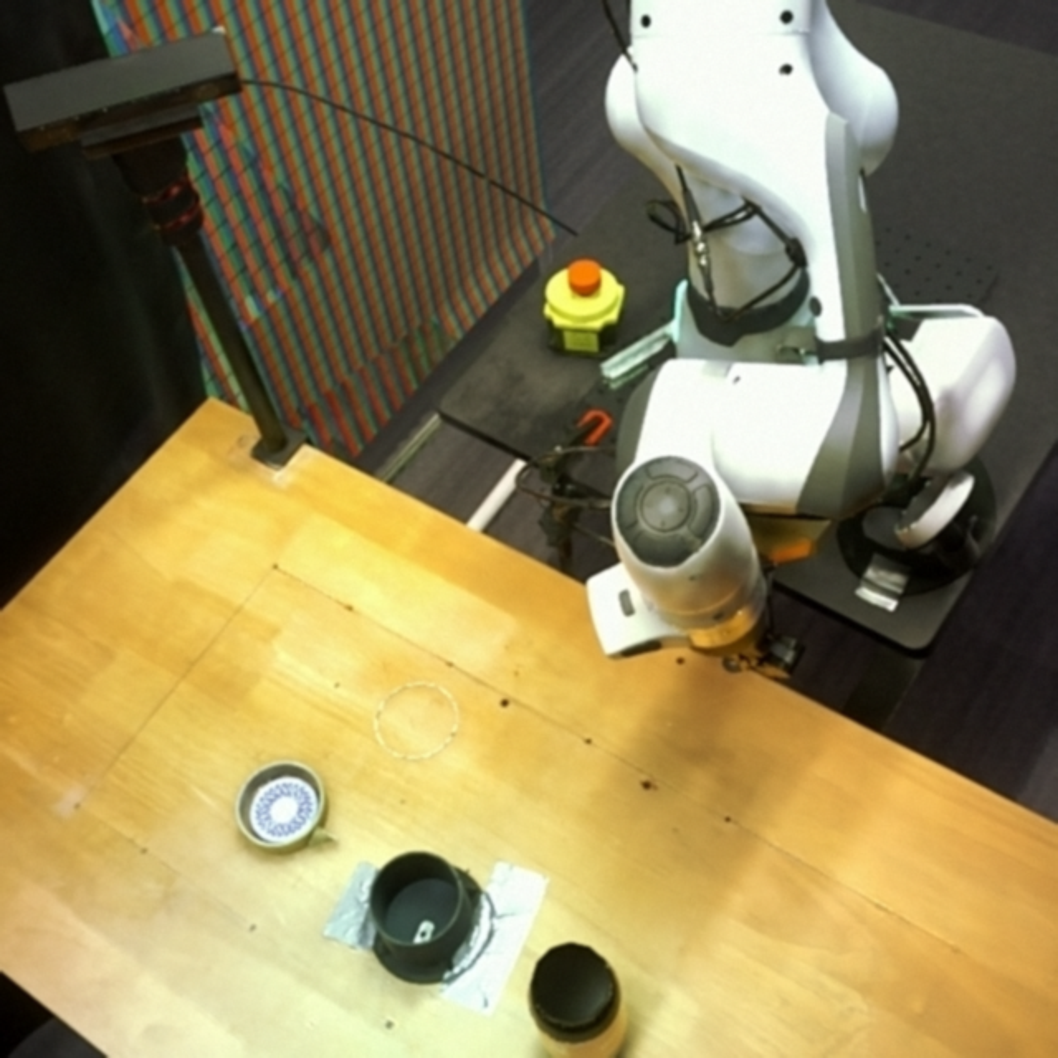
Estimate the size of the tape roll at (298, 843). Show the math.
Actual size ~ 8.5 cm
Edges: (236, 819), (328, 797)
Apparent size = sqrt((328 - 236)**2 + (819 - 797)**2) = 95 px
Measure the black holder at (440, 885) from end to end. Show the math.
Actual size ~ 11.3 cm
Edges: (397, 978), (438, 854)
Apparent size = sqrt((438 - 397)**2 + (978 - 854)**2) = 131 px
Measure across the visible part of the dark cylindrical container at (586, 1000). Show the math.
Actual size ~ 7.2 cm
Edges: (527, 1000), (623, 1000)
Apparent size = 623 - 527 = 96 px
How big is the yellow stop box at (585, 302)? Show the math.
Actual size ~ 11.2 cm
Edges: (580, 358), (589, 261)
Apparent size = sqrt((589 - 580)**2 + (358 - 261)**2) = 97 px
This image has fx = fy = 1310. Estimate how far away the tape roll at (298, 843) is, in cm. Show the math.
Depth = focal length * actual size / apparent size = 1310 * 8.5 / 95 = 117.2 cm
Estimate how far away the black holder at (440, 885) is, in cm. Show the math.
Depth = focal length * actual size / apparent size = 1310 * 11.3 / 131 = 113.0 cm
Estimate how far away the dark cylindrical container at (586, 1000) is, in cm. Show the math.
Depth = focal length * actual size / apparent size = 1310 * 7.2 / 96 = 98.2 cm
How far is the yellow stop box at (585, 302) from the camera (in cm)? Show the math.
Depth = focal length * actual size / apparent size = 1310 * 11.2 / 97 = 151.3 cm
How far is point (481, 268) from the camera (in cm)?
248.2
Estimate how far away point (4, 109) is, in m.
1.157
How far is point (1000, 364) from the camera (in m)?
1.180
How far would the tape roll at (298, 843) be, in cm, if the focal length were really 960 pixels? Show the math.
Depth = focal length * actual size / apparent size = 960 * 8.5 / 95 = 85.9 cm
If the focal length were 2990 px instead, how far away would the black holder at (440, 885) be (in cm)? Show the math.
Depth = focal length * actual size / apparent size = 2990 * 11.3 / 131 = 257.9 cm
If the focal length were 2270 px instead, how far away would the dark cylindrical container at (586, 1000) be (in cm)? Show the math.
Depth = focal length * actual size / apparent size = 2270 * 7.2 / 96 = 170.2 cm
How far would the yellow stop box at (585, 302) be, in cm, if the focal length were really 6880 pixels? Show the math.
Depth = focal length * actual size / apparent size = 6880 * 11.2 / 97 = 794.4 cm
